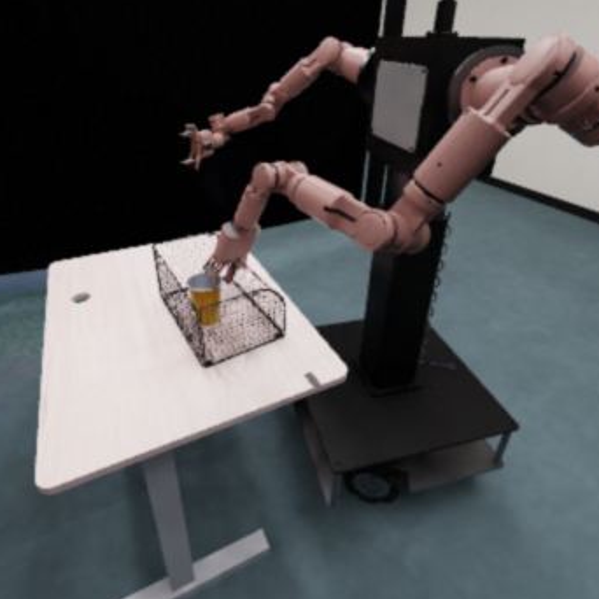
(1) the depth at the spot at (323,126)?
A) 7.42 meters
B) 2.34 meters
C) 4.17 meters
D) 13.23 meters
Solution: B
(2) So how far is the spot at (358,515) from the spot at (76,27)?
A) 2.12 meters
B) 3.15 meters
Solution: A
(3) The spot at (268,547) and the spot at (519,408): how much farther off is the second one?
A) 0.47 meters
B) 0.72 meters
Solution: A
(4) So which is further, the spot at (366,496) or the spot at (298,305)?
A) the spot at (298,305)
B) the spot at (366,496)
Solution: A
